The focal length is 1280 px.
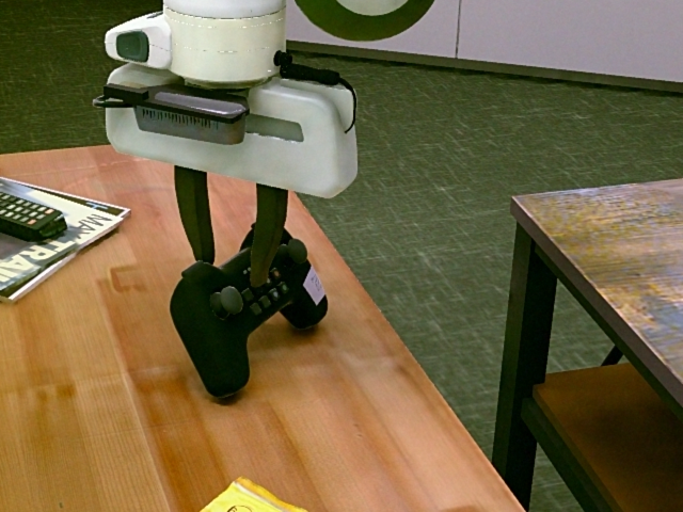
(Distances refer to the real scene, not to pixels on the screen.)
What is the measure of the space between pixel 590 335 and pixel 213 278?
1.164 meters

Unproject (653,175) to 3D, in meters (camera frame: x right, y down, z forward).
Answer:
(0.641, -0.165, 2.627)

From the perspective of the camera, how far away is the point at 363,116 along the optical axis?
287.5 cm

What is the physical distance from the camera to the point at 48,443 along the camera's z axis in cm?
93.5

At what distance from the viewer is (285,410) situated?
3.226ft

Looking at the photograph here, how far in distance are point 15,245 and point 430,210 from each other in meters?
1.333

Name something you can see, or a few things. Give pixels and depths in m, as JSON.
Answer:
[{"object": "magazine", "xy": [20, 291], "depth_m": 1.125}, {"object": "black game controller", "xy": [224, 290], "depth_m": 0.972}, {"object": "black remote control", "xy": [34, 224], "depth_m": 1.195}]

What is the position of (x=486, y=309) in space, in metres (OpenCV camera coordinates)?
(0.237, 0.088, 2.096)

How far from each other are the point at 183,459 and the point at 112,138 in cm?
25.4

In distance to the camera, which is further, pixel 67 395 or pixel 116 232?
pixel 116 232

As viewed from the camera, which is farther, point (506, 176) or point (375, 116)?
point (375, 116)

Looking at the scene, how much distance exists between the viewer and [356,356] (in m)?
1.057

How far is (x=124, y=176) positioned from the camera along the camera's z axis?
4.500 feet

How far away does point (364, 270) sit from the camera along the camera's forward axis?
2207 millimetres

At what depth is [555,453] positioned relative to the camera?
111.1 centimetres

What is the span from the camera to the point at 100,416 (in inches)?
38.09

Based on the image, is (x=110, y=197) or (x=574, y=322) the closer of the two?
(x=110, y=197)

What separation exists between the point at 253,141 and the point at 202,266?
11.4 centimetres
